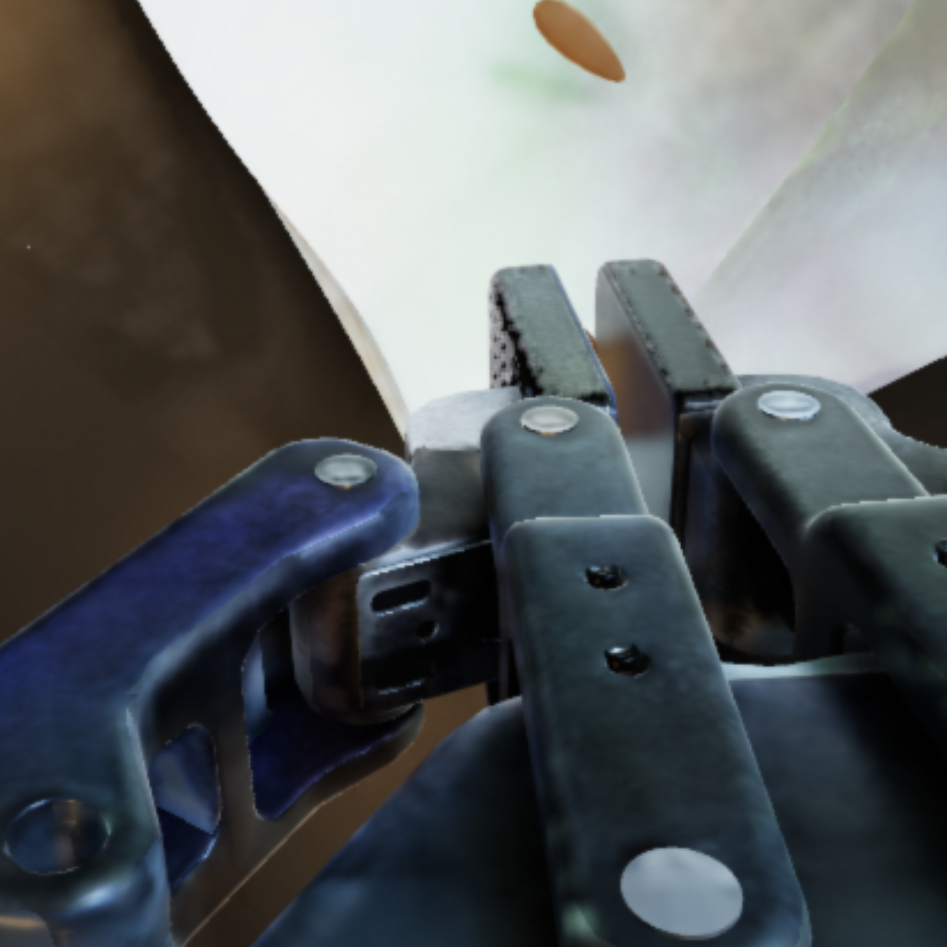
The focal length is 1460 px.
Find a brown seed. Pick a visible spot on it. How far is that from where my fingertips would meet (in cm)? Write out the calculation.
Where the fingertips would meet: at (574, 341), depth ≈ 16.8 cm
Brown seed: at (559, 17), depth ≈ 21.7 cm
Ahead = object depth - fingertip depth = 21.7 - 16.8 = 4.9 cm
Right of the fingertips ≈ 0.8 cm
Down from the fingertips ≈ -5.2 cm
Total distance = √(ahead² + right² + down²) = √(4.9² + 0.8² + (-5.2)²) = 7.2 cm
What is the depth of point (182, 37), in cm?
23.3
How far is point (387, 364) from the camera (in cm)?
24.5
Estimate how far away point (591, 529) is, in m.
0.100
